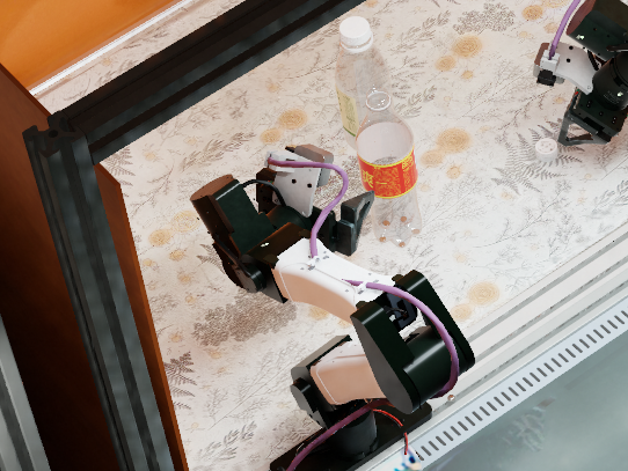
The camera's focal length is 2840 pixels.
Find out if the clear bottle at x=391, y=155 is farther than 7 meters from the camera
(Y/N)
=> N
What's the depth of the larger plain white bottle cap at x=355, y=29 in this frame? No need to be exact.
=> It's about 3.5 meters away.
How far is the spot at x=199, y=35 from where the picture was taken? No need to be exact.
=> It's roughly 2.4 meters from the lens.
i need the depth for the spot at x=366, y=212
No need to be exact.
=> Looks like 3.4 meters.
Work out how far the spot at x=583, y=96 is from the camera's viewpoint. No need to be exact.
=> Estimated at 3.5 meters.
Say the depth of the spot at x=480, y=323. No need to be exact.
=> It's 3.5 meters away.
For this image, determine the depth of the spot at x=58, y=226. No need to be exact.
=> The camera is 2.5 meters from the spot at x=58, y=226.
